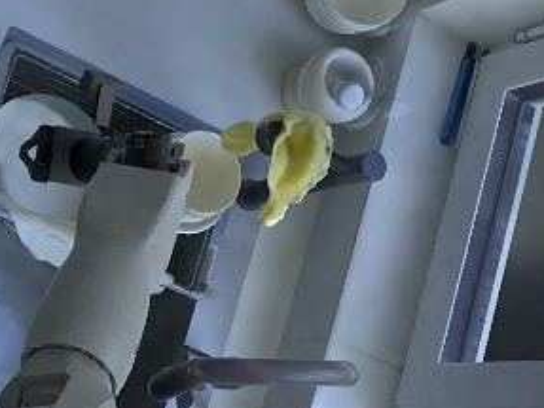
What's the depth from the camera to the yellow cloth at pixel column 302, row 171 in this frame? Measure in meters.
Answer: 1.58 m
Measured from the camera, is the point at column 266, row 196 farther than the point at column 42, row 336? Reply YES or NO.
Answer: YES
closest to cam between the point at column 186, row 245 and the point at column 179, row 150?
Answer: the point at column 179, row 150
